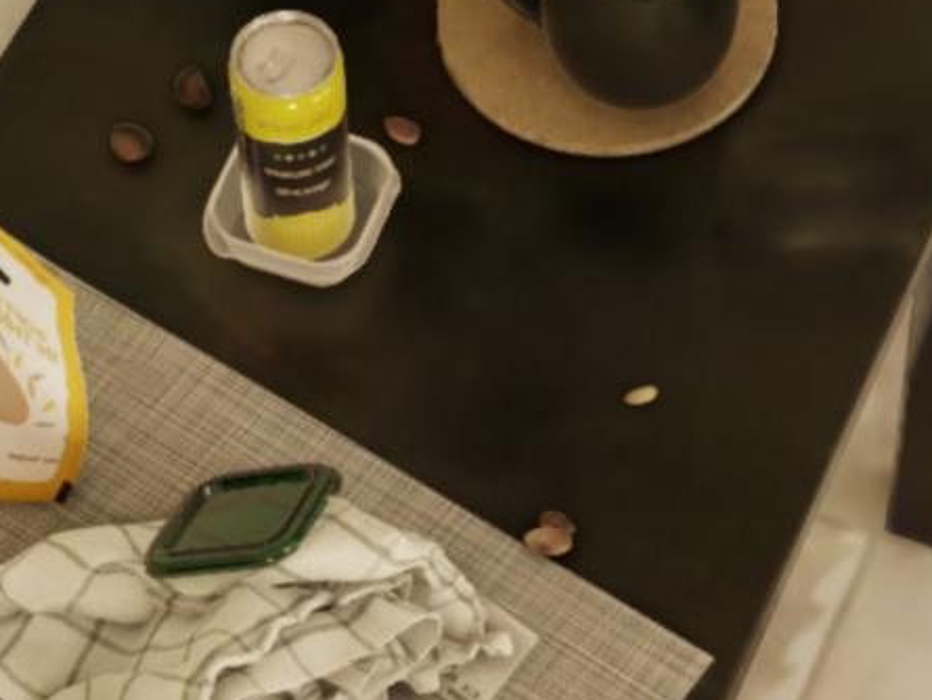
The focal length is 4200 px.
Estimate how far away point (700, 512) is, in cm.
208.8
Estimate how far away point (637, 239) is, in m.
2.185
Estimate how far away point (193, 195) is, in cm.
221.4
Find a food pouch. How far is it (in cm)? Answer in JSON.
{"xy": [32, 443], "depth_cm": 207.4}
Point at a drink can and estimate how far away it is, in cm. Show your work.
Pixel: (304, 187)
Endpoints: (237, 141), (347, 129)
Size in the image = √((347 − 237)² + (141 − 129)²) = 111 px
True size ≈ 5.6 cm
Depth = focal length × true size ÷ size in the image = 4200 × 5.6 ÷ 111 = 211.9 cm
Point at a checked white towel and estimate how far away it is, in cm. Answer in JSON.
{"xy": [390, 619], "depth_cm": 200.4}
